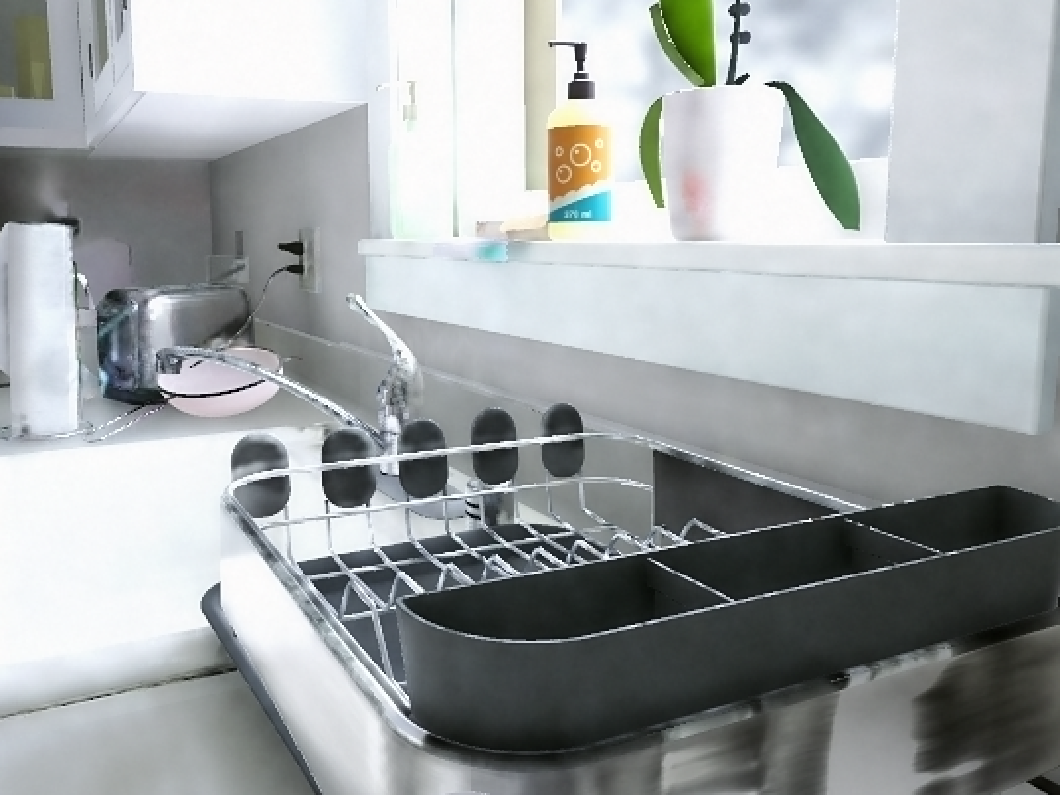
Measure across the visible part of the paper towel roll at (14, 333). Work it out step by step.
Physical span ≈ 28.7 cm
Edge pixels: (14, 221), (14, 435)
Span in pixels = 435 - 221 = 214 px
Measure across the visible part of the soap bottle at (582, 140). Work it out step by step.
Physical span ≈ 6.0 cm
Edge pixels: (548, 140), (615, 140)
Span in pixels = 615 - 548 = 67 px
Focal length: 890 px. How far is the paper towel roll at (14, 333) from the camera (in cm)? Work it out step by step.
Distance from the camera = focal length * physical span / span in pixels = 890 * 28.7 / 214 = 119.4 cm
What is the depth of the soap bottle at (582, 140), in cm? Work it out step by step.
Distance from the camera = focal length * physical span / span in pixels = 890 * 6.0 / 67 = 79.7 cm
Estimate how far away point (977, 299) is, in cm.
47.9
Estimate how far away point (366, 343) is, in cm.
137.9
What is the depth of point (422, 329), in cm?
118.4
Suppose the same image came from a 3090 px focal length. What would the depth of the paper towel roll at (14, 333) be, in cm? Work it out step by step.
Distance from the camera = focal length * physical span / span in pixels = 3090 * 28.7 / 214 = 414.4 cm
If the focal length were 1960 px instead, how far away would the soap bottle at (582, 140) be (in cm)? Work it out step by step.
Distance from the camera = focal length * physical span / span in pixels = 1960 * 6.0 / 67 = 175.5 cm
